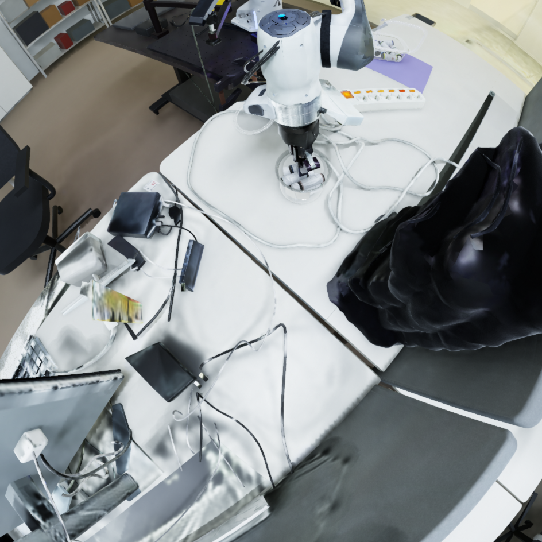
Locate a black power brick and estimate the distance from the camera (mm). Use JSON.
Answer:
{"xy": [178, 378], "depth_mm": 533}

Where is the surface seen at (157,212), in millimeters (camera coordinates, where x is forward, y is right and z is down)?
(631, -277, -143)

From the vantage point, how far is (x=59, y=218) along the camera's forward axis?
148.3 centimetres

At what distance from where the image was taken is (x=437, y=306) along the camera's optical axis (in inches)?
9.92

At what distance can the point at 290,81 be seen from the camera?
324mm

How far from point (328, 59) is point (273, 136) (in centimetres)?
36.7

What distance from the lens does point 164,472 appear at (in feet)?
1.64

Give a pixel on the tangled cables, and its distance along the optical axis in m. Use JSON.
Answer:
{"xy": [297, 245], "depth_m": 0.613}

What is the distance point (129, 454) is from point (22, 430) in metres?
0.35

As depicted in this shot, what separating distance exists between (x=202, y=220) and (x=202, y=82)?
4.494 feet

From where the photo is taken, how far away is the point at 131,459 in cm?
50.1

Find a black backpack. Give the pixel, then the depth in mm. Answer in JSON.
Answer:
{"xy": [444, 277], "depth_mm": 214}

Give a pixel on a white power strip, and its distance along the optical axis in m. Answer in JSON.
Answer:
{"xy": [391, 95], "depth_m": 0.711}

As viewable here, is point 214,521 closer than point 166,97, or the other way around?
point 214,521

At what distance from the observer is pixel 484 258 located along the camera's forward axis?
186mm

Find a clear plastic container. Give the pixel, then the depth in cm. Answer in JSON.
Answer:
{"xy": [402, 39], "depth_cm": 64.2}

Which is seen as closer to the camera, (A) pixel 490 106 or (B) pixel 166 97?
(A) pixel 490 106

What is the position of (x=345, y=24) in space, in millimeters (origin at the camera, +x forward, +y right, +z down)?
(294, 114, -369)

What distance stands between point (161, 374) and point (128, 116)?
6.445 feet

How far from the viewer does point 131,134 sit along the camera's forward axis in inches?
63.64

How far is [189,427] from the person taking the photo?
20.88 inches

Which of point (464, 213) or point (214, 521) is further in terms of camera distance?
point (214, 521)
